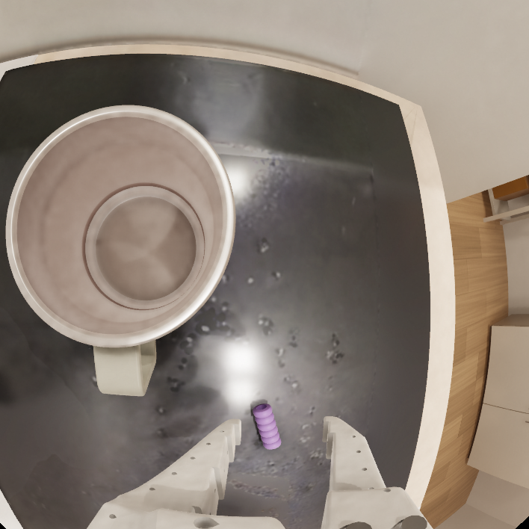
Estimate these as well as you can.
Q: Which is closer to the manipulator's fingertips, the spot at pixel column 340, row 77 or the purple pen grip?
A: That's the purple pen grip.
Q: How far sideways must you move the gripper to be aligned with the spot at pixel column 256, row 13?
A: 0.9cm left, approximately.
Q: If the hand keeps moving straight where it points, how far until the fingertips are level with the spot at pixel column 256, row 13?
A: Still 5.5cm.
Q: Homework: in the wrist camera image, how far above or below the gripper axis is the spot at pixel column 471, row 71?
A: 28.5cm up in the wrist view.
Q: By how much, and which way, is the spot at pixel column 471, row 71 off to the side of the gripper?
A: Maybe 24.5cm right.
Q: camera view, up or down, to get the fingers pointed at the spot at pixel column 256, row 13
A: It's up.
